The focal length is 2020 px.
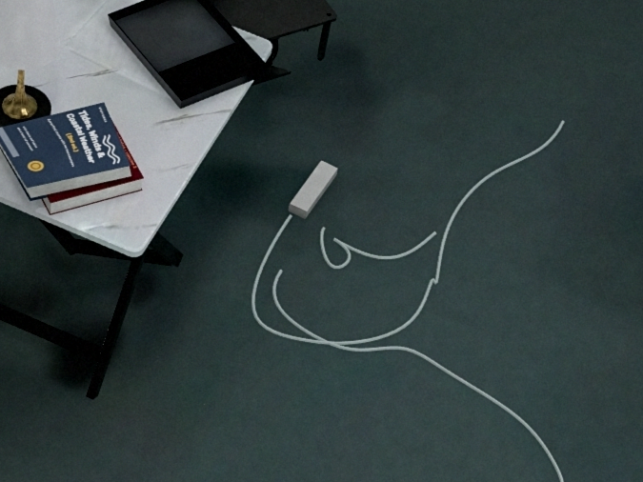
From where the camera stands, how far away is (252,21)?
5177 millimetres

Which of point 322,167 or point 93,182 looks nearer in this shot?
point 93,182

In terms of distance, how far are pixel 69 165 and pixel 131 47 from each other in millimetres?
442

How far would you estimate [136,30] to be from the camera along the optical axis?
14.570ft

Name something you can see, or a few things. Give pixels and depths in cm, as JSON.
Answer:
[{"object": "red book", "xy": [75, 196], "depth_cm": 407.6}, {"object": "thick blue book", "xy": [74, 147], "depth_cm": 410.2}, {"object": "table lamp", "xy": [26, 27], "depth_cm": 398.2}, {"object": "black tray", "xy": [178, 51], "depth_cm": 441.5}, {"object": "white power strip", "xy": [317, 184], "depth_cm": 519.1}]

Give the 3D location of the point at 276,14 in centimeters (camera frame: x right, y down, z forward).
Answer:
(-11.5, -58.3, 520.5)

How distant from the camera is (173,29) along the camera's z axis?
4459 millimetres

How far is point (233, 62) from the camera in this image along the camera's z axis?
4419mm

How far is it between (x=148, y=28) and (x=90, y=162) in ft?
1.615

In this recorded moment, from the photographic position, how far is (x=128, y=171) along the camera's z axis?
4104 mm

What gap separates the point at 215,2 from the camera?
17.071 ft

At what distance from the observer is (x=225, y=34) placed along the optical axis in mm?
4470

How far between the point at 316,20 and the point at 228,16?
23.0cm

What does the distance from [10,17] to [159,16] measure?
0.571 metres

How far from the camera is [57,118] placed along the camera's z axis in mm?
4153

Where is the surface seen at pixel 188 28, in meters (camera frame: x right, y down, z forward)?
(-0.295, -0.472, 4.468)

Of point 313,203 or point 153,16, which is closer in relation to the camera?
point 153,16
